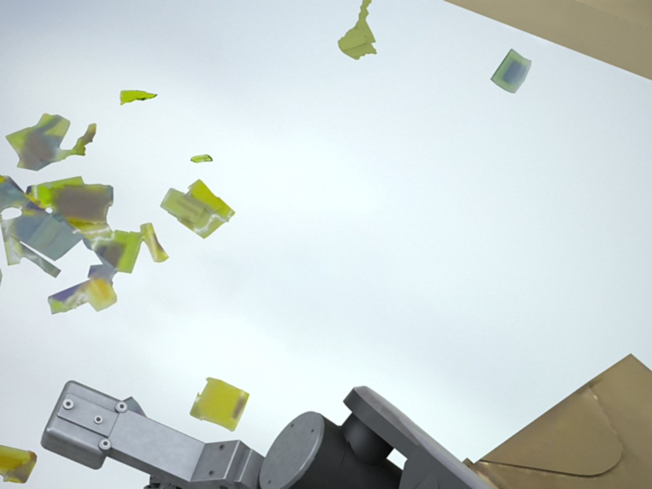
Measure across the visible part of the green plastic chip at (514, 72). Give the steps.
Actual size ≈ 2.6 cm
Endpoints: (500, 63), (524, 79)
Size in pixels = √((524 − 500)² + (79 − 63)²) = 29 px
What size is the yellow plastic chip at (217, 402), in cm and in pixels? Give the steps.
Actual size ≈ 3.9 cm
Endpoints: (197, 394), (242, 413)
Size in pixels = √((242 − 197)² + (413 − 394)²) = 49 px
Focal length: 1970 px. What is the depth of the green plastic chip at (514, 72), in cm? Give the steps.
Distance from the camera = focal length × actual size ÷ size in pixels = 1970 × 2.6 ÷ 29 = 176.6 cm
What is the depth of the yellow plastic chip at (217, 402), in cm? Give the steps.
Distance from the camera = focal length × actual size ÷ size in pixels = 1970 × 3.9 ÷ 49 = 156.8 cm
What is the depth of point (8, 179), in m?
1.618
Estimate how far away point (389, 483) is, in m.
1.210
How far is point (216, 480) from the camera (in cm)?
123.8
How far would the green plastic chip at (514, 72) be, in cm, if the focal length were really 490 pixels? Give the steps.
Distance from the camera = focal length × actual size ÷ size in pixels = 490 × 2.6 ÷ 29 = 43.9 cm
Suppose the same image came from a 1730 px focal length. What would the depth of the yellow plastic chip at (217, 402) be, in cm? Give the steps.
Distance from the camera = focal length × actual size ÷ size in pixels = 1730 × 3.9 ÷ 49 = 137.7 cm
